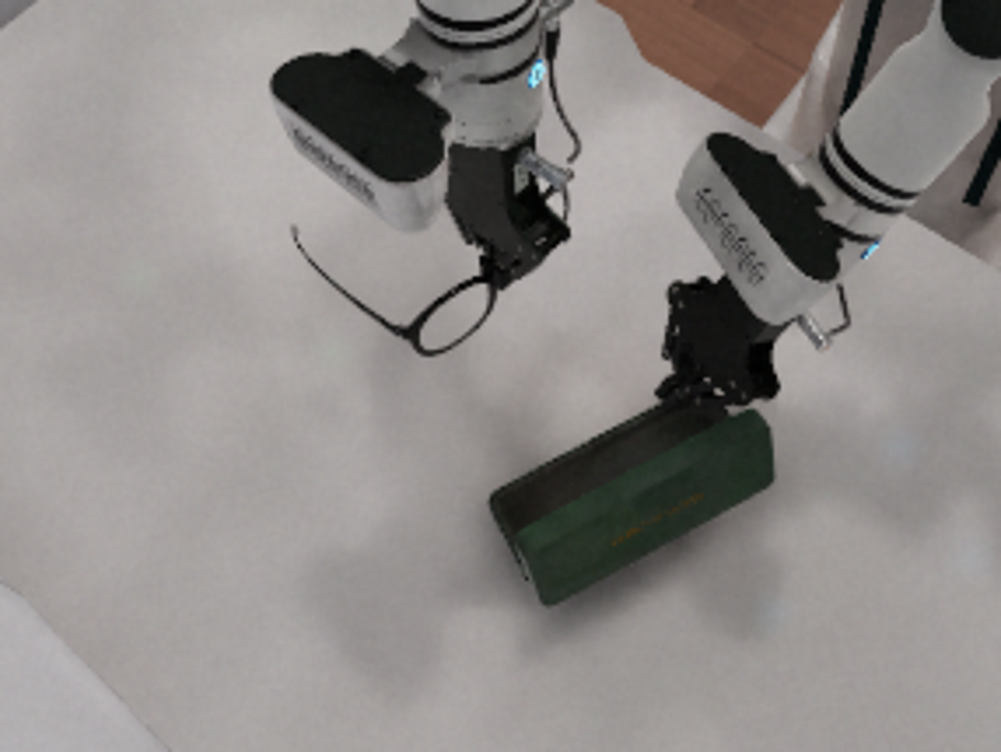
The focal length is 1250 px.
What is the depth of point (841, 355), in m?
0.84
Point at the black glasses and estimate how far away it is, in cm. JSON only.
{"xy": [428, 327], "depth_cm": 72.9}
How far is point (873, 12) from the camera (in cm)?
114.5
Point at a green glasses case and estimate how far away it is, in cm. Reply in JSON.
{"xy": [638, 494], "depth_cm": 69.8}
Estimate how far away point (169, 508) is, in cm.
81.2
